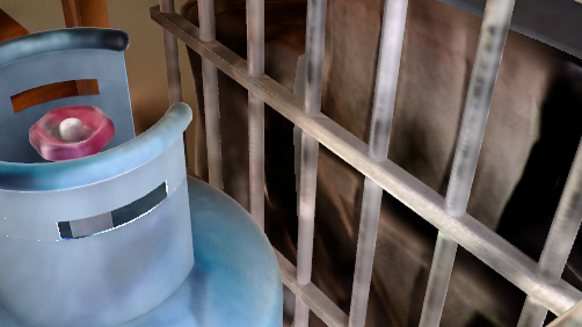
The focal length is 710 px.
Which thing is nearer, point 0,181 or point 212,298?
point 0,181

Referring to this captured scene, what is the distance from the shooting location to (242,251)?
61.7 cm

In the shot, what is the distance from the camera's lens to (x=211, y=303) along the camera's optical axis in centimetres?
56.4

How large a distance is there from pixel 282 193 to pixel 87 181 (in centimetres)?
52.4

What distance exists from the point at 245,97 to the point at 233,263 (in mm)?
342

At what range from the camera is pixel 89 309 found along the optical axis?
51.5 centimetres

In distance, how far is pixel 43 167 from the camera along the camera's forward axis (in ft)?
1.402

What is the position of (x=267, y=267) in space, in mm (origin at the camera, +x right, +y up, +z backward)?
(-21, -91, -625)

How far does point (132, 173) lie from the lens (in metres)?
0.461

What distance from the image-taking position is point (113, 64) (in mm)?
581

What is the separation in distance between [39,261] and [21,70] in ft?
0.562

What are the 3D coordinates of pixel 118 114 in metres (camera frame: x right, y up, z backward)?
(-0.150, 0.043, -0.613)

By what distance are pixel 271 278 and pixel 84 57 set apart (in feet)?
0.810

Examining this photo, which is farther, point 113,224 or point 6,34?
point 6,34

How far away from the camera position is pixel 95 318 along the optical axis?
1.712ft

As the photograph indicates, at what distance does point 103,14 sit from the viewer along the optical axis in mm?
826

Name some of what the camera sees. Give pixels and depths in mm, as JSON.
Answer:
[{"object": "blue gas cylinder", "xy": [137, 248], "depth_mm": 500}]

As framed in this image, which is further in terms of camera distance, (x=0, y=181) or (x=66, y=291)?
(x=66, y=291)
